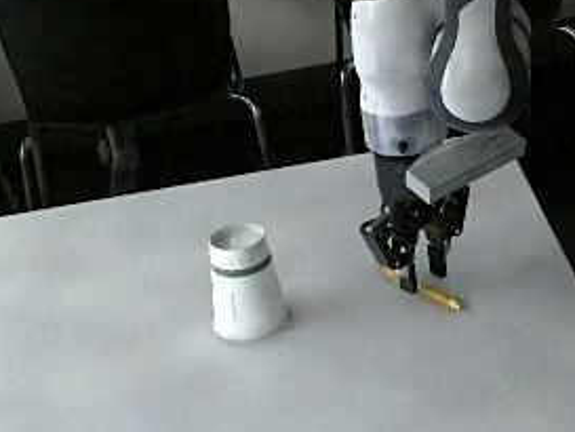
Is the breadth of the white paper cup near (x=255, y=279) smaller than 4 cm? Answer in JSON.
=> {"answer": false}
Please tell me how long the white paper cup near (x=255, y=279) is. Answer in cm. Round it. Answer in JSON.
=> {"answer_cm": 13}
Give me the direct distance from the white paper cup near (x=255, y=279) to the chair near (x=74, y=5). Answer in cm. Round it. Answer in JSON.
=> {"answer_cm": 128}
Which is closer to the camera if you compare the chair near (x=74, y=5) and the white paper cup near (x=255, y=279)? Answer in JSON.
=> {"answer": "white paper cup"}
